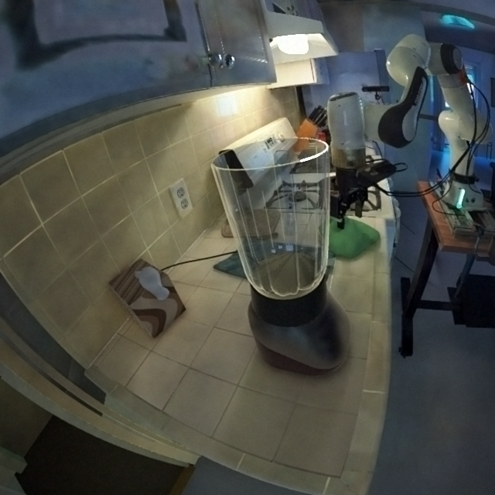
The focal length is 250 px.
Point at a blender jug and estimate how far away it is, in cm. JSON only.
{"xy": [264, 186], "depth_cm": 21.8}
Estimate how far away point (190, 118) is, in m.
0.742
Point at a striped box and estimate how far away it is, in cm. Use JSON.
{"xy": [134, 285], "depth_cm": 51.0}
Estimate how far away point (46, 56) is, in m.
0.114
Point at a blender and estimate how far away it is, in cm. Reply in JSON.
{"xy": [325, 340], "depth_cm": 35.2}
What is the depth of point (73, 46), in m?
0.133
